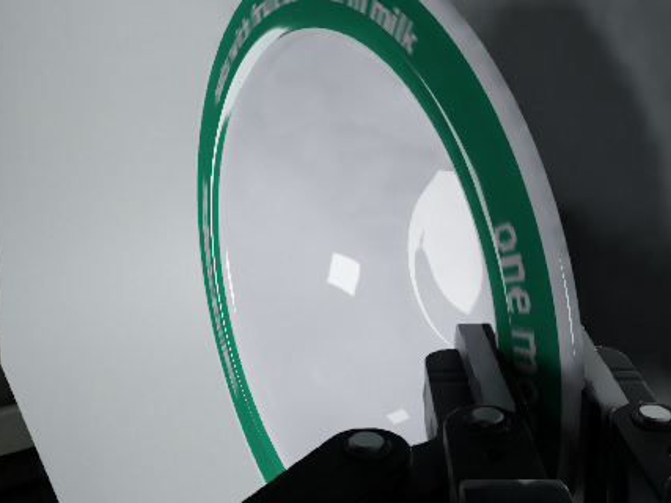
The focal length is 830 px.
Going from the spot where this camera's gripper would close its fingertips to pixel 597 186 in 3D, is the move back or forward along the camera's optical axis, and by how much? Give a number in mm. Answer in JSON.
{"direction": "forward", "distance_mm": 25}

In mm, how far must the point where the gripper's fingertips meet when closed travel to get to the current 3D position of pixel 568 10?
84

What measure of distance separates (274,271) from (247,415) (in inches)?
1.81

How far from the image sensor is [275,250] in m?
0.260

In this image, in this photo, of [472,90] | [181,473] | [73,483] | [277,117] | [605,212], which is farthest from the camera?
[73,483]

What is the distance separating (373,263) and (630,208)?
0.091 meters

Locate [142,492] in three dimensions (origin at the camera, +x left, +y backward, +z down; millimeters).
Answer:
(129, -557, 162)

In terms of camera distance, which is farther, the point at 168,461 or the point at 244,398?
the point at 168,461

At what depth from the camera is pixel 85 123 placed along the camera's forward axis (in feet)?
1.731

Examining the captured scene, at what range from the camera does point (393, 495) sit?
0.113m

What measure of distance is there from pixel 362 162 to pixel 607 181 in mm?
77

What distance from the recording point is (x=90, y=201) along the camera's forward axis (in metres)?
0.548

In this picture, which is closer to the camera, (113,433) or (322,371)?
(322,371)

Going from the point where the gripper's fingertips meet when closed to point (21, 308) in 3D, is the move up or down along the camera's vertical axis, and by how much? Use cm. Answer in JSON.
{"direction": "down", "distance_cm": 3.2}

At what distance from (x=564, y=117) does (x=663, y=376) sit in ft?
0.209

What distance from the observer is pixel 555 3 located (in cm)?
19.3

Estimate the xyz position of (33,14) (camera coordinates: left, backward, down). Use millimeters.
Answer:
(214, -592, -168)

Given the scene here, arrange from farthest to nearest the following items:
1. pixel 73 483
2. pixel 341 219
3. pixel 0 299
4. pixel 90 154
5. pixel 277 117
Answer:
pixel 0 299 → pixel 73 483 → pixel 90 154 → pixel 341 219 → pixel 277 117

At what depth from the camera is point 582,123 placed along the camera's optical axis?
192mm

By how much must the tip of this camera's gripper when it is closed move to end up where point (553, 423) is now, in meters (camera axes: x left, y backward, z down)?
(0.000, 0.028, 0.005)

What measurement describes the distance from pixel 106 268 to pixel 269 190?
12.55 inches

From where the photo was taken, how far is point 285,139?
0.791 ft

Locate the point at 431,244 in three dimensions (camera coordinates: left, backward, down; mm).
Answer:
(-27, -235, -2)

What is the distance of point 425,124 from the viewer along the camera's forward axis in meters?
0.219

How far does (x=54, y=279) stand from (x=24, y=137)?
0.119 meters

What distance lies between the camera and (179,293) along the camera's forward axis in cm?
43.4

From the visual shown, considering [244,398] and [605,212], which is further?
[244,398]
